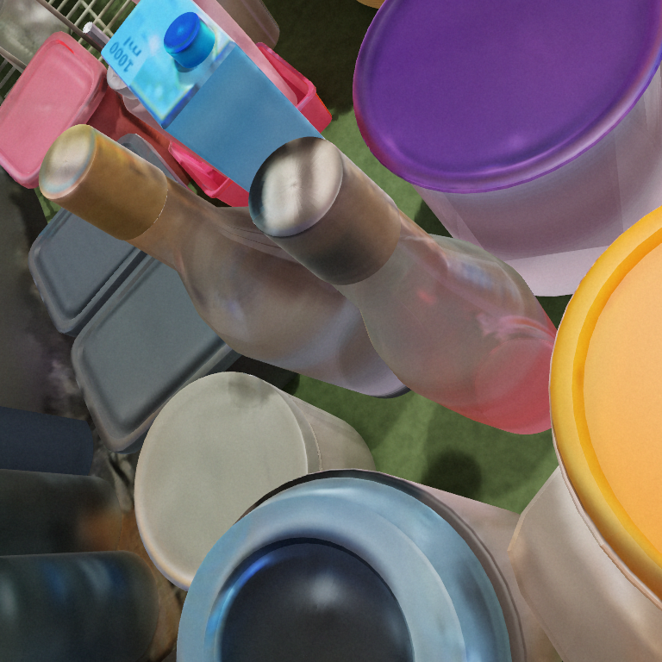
What's the z-distance of the point at (437, 626) from the camera? Give it in mm. Just the number.
173
Which one is deeper in the image, the point at (636, 538) or the point at (31, 180)?
point at (31, 180)
How far off is the point at (189, 472) from whoever took this picture? Give it in mm. Just the number.
363
Guess how far the point at (352, 280) is from the lens. Give it in mm. Just the number.
180
